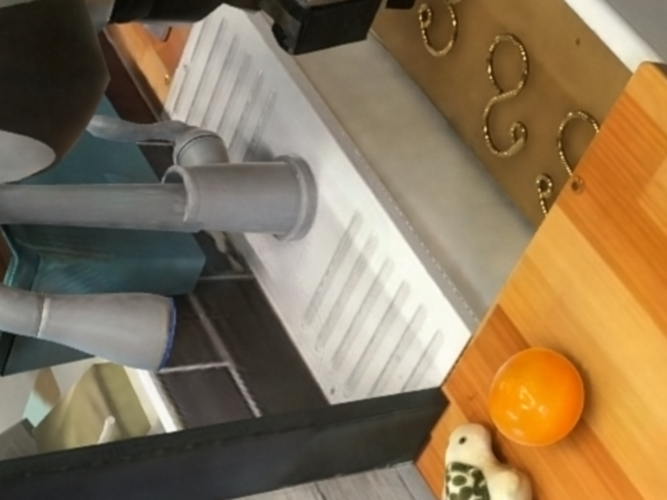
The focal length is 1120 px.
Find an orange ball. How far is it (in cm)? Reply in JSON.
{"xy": [523, 414], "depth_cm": 47.4}
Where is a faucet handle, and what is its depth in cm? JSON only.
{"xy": [100, 129], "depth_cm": 61.2}
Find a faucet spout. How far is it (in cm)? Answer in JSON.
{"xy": [130, 327], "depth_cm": 50.5}
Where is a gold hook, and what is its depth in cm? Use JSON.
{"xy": [454, 0], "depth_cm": 66.8}
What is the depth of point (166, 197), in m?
0.595
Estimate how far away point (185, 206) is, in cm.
60.1
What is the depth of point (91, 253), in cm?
58.8
